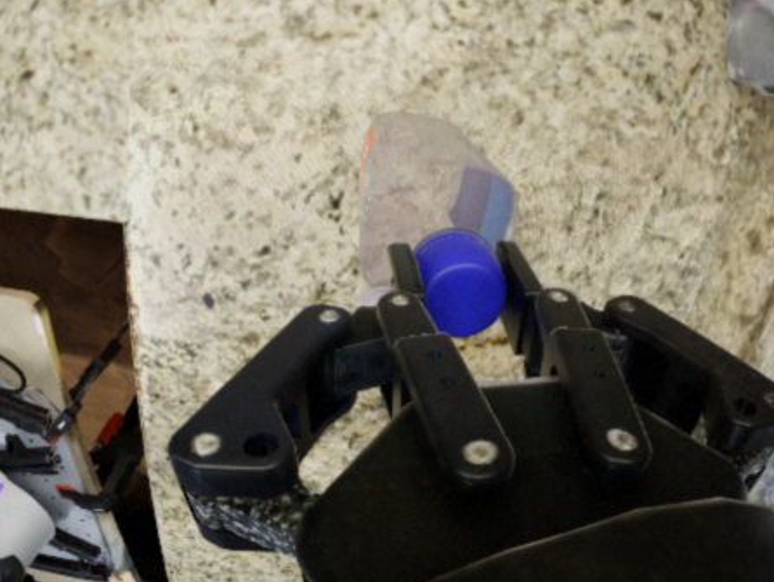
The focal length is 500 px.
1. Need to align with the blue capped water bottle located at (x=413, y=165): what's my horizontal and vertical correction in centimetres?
left by 1.2 centimetres; up by 3.0 centimetres
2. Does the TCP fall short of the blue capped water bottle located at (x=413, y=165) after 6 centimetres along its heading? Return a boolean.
false
